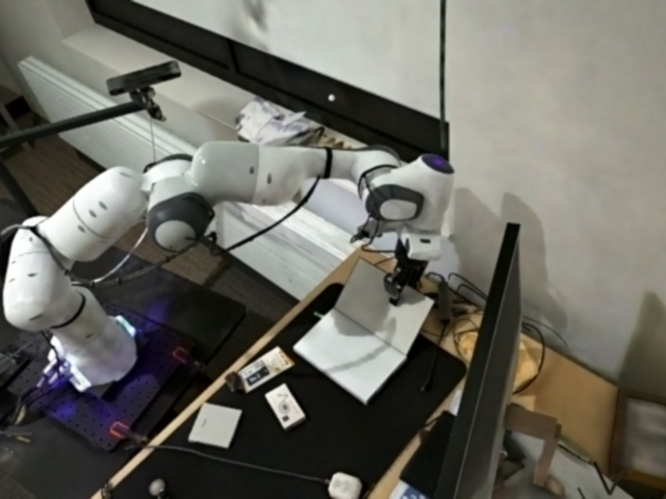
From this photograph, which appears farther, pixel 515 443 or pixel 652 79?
pixel 515 443

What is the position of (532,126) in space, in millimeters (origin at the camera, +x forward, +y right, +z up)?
(1158, 377, 233)

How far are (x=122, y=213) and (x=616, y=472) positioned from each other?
101.1 cm

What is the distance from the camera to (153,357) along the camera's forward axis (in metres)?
1.47

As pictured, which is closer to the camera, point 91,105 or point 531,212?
point 531,212

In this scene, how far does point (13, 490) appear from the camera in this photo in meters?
2.09

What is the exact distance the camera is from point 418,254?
1.19m

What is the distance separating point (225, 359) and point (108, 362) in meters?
0.96

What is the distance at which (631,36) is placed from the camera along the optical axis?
36.22 inches

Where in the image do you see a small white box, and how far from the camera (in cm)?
(290, 415), 128.1 cm

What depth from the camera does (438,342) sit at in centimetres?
136.0

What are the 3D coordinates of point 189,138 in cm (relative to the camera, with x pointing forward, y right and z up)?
(232.5, -54.2, 42.0)

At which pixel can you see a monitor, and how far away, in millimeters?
(470,431), 795 millimeters

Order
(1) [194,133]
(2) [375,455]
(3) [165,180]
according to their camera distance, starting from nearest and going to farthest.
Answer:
(3) [165,180], (2) [375,455], (1) [194,133]

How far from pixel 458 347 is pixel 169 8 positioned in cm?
148.5

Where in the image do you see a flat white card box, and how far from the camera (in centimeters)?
(209, 428), 129.2 centimeters

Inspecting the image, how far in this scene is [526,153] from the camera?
1212mm

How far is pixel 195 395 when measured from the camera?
2.23 meters

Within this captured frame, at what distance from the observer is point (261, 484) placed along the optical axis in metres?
1.21

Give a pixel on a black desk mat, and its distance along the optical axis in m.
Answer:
(327, 441), 1.248 m

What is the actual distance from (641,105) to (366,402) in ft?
2.50

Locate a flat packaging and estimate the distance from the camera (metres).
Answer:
(279,362), 1.387 metres
